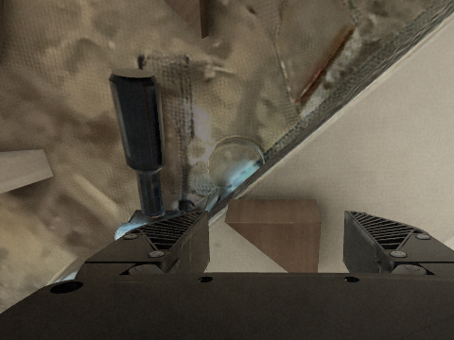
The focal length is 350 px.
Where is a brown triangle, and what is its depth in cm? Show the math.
Position in the image: (294, 237)
Edge pixels: (272, 199), (272, 260)
Apparent size = 260 - 199 = 61 px
True size ~ 3.4 cm
Depth = focal length * true size / apparent size = 350 * 3.4 / 61 = 19.5 cm
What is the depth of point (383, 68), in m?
0.18
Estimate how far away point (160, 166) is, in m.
0.23
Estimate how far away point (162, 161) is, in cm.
23.0
